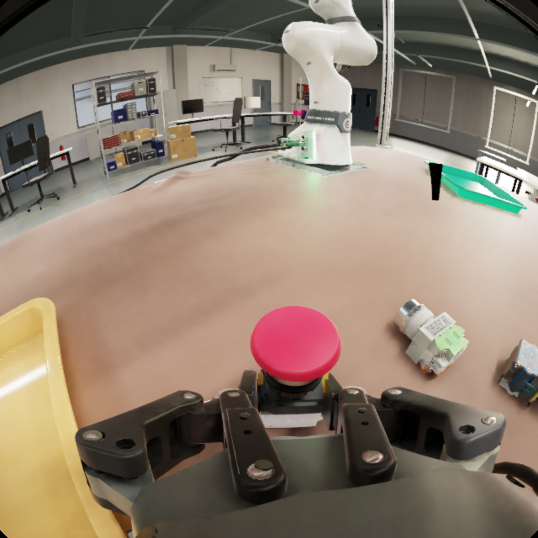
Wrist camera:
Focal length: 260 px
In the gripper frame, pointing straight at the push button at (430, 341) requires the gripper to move up.
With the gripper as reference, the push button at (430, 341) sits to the right.
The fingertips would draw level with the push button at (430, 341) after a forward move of 0.008m.
